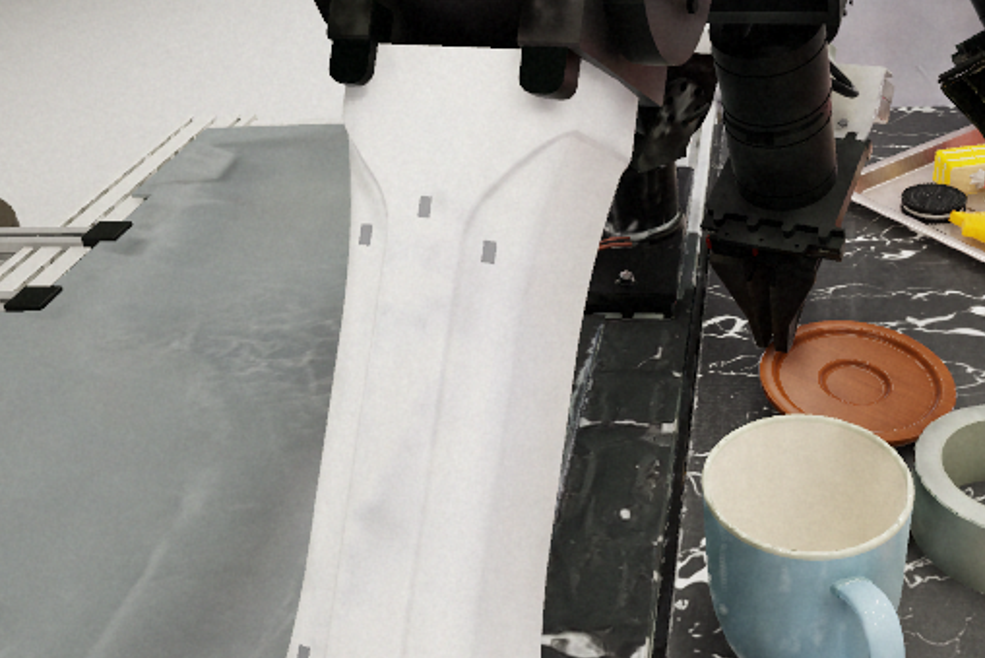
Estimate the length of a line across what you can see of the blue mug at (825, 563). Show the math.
True size ≈ 7.9 cm
Edge pixels: (705, 563), (905, 563)
Apparent size = 905 - 705 = 200 px
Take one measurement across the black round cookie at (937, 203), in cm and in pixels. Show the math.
True size ≈ 4.7 cm
Edge pixels: (902, 203), (967, 203)
Apparent size = 967 - 902 = 65 px
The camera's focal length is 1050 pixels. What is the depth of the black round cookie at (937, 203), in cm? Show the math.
Depth = focal length * true size / apparent size = 1050 * 4.7 / 65 = 75.9 cm
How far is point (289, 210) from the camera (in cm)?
94.6
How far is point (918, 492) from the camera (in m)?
0.515
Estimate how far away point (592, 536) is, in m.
0.562
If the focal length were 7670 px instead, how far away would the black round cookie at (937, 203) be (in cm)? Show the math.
Depth = focal length * true size / apparent size = 7670 * 4.7 / 65 = 554.6 cm
